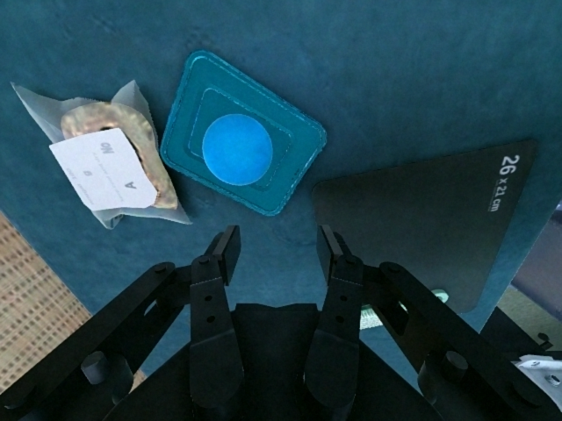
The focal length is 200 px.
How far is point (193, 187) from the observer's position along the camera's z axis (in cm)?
23.7

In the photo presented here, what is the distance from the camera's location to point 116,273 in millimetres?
301

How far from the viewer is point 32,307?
0.44m

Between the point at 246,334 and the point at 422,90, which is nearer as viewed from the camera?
the point at 246,334

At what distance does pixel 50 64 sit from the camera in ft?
0.59

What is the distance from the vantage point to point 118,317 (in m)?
0.07

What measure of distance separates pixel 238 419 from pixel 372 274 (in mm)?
76

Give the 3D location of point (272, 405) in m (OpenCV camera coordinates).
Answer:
(-0.002, 0.047, 0.048)

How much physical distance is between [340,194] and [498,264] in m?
0.28

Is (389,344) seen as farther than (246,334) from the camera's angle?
Yes

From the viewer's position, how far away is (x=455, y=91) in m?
0.19

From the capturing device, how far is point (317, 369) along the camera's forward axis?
4.8 centimetres

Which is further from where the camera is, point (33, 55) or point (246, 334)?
point (33, 55)

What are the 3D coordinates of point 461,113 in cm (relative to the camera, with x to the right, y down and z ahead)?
(18.4, -9.9, 20.3)

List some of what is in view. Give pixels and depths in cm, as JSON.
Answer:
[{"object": "blue ball", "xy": [250, 148], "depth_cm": 15.8}]

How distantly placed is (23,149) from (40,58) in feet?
0.33

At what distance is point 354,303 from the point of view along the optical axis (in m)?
0.07

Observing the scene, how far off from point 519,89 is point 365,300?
26.8 cm
